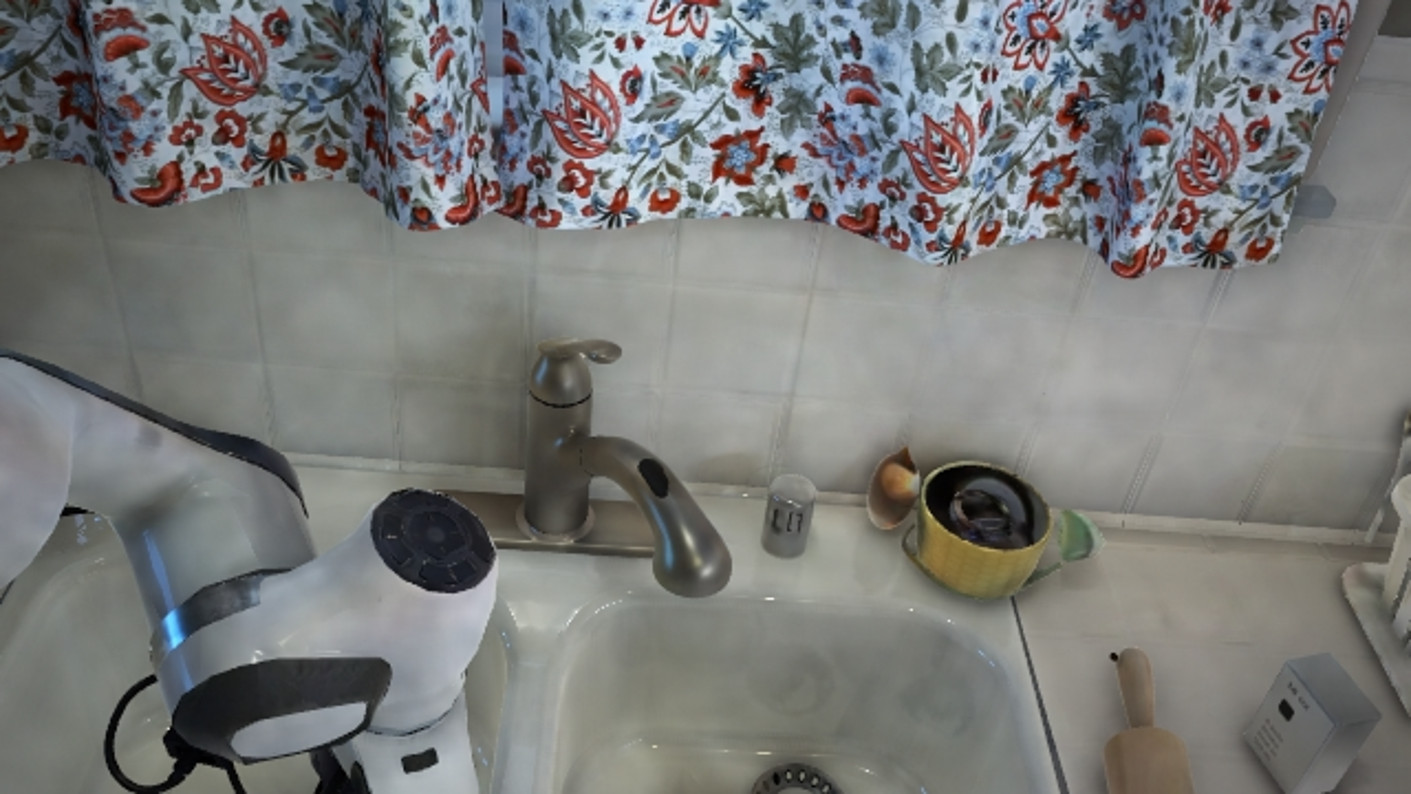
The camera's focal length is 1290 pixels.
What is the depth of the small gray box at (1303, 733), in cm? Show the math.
True size ≈ 10.1 cm
Endpoints: (1274, 778), (1346, 670)
Apparent size = √((1346 − 1274)² + (778 − 670)²) = 130 px
Depth = focal length × true size / apparent size = 1290 × 10.1 / 130 = 100.2 cm
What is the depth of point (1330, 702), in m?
0.93
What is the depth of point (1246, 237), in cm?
93.7
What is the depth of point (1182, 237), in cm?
93.3
